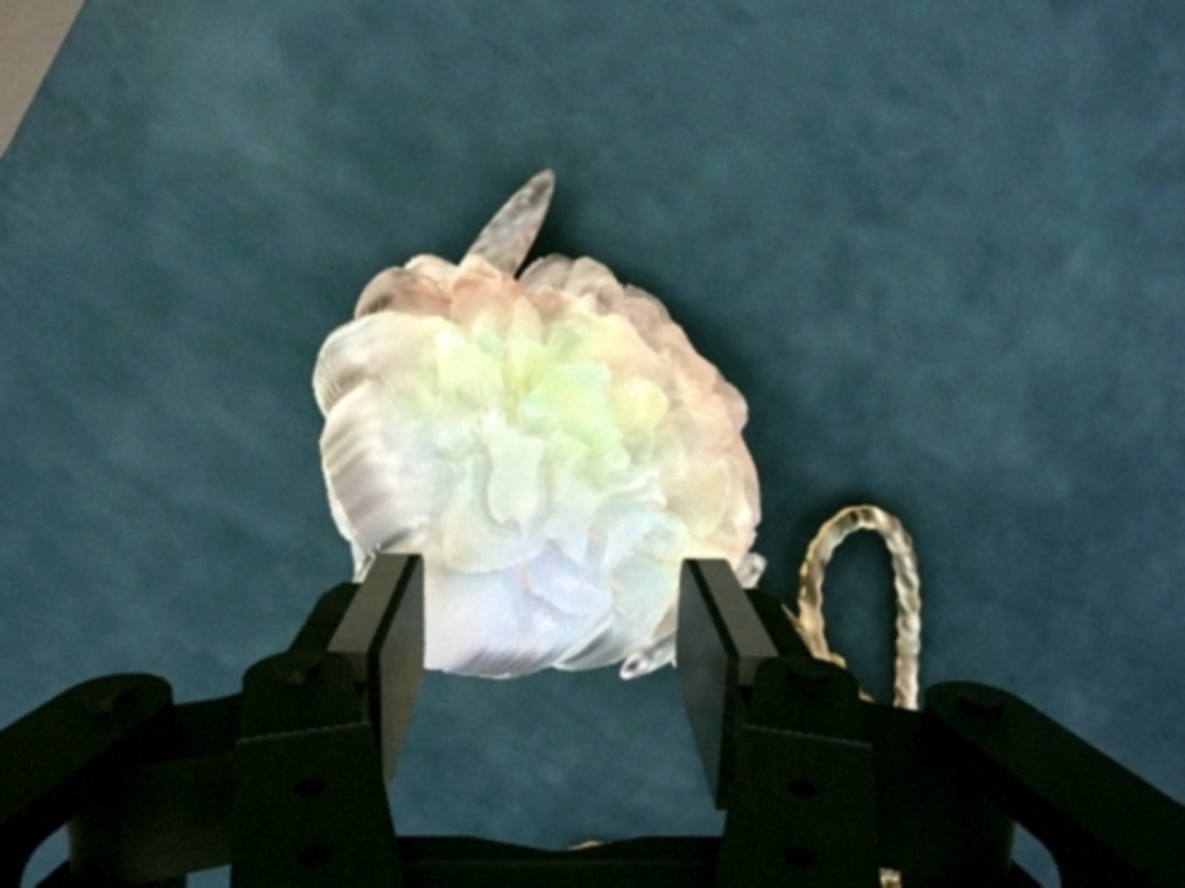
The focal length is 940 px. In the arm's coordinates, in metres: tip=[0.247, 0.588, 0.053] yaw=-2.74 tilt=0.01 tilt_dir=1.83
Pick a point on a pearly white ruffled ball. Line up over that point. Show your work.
Pearly white ruffled ball: pixel (617, 428)
Spot straight below the gripper: (551, 519)
Gap right in the image ≈ 0.014 m
Gap up in the image ≈ 0.017 m
Image right, in the arm's axes = (cos(yaw), sin(yaw)) = (cos(-2.74), sin(-2.74)) = (-0.920, -0.391)
Image up, in the arm's axes = (-sin(yaw), cos(yaw)) = (0.391, -0.920)
Move = gap right * image right + gap up * image up = 0.014 * (-0.920, -0.391) + 0.017 * (0.391, -0.920) = (-0.006, -0.021) m
Goal = tip + move = (0.247, 0.588) + (-0.006, -0.021) = (0.241, 0.567) m
Length of the move = sqrt((-0.006)^2 + (-0.021)^2) = 0.022 m
Lined up before moving (within 0.02 m)? 0.022 >= 0.02, so no
